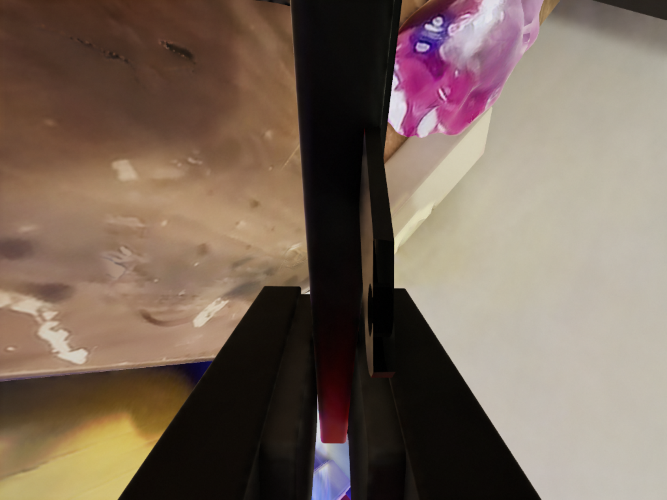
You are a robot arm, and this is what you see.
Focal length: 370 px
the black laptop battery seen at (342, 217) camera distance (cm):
3
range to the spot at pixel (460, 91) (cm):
22
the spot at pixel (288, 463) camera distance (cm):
3
